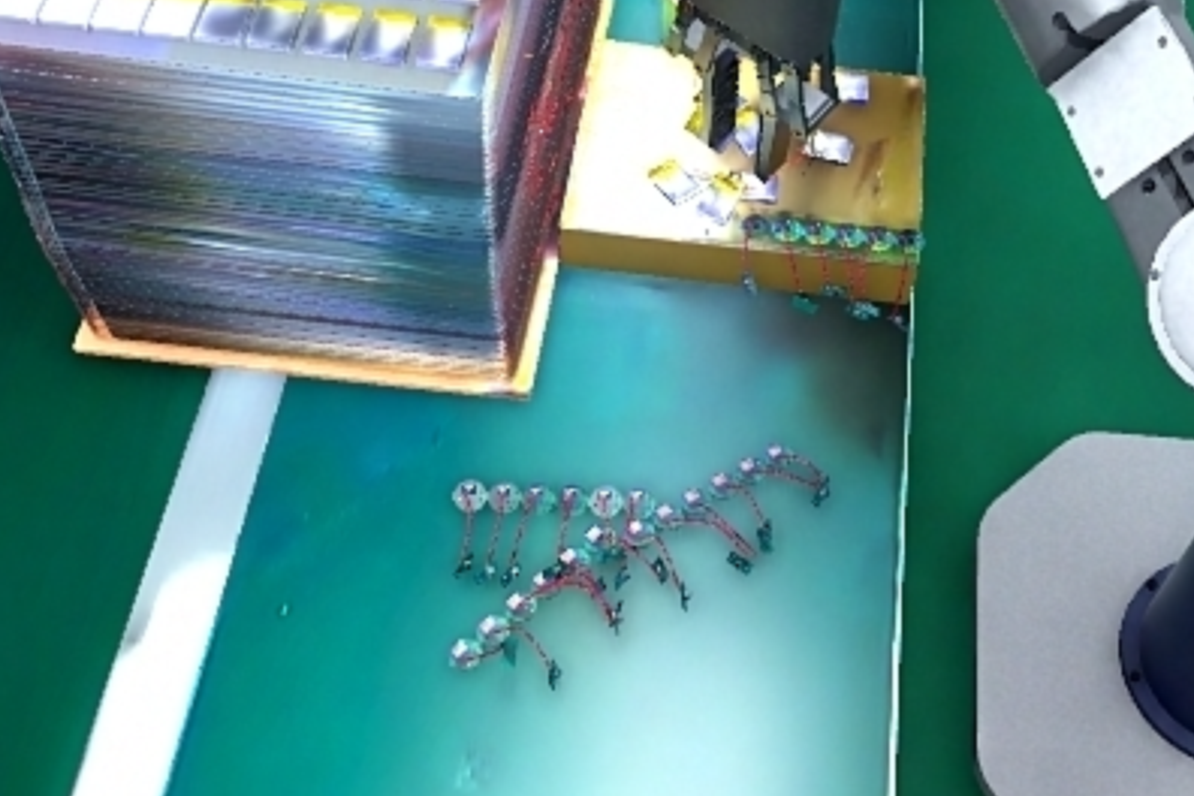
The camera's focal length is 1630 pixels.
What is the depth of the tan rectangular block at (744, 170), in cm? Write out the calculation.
Actual span ~ 20.9 cm
Opposite edges: (572, 151), (921, 191)
Span in pixels = sqrt((921 - 572)**2 + (191 - 151)**2) = 351 px
Depth = focal length * actual span / span in pixels = 1630 * 20.9 / 351 = 97.1 cm
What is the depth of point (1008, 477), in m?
1.757
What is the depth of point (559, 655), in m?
0.828
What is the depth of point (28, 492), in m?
0.856
